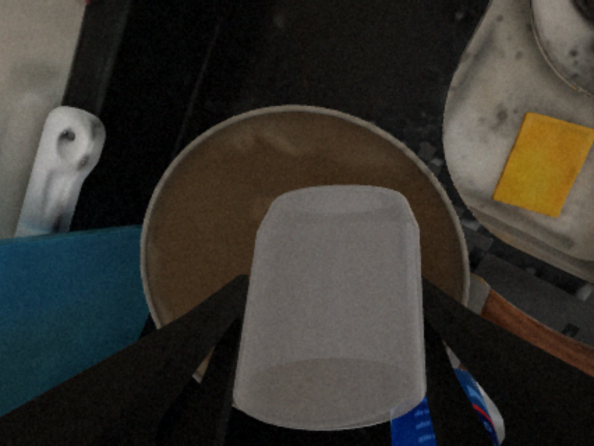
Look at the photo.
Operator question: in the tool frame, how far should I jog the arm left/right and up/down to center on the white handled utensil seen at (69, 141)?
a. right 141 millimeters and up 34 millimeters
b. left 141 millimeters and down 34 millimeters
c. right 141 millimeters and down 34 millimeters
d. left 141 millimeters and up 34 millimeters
d
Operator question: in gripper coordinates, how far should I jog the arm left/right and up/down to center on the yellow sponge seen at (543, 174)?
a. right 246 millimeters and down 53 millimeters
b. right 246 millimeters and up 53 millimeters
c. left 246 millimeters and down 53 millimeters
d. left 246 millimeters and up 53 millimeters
a
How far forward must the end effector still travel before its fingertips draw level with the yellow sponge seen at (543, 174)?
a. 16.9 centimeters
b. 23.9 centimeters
b
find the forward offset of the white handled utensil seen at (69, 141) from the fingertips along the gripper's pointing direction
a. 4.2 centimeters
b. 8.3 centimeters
b
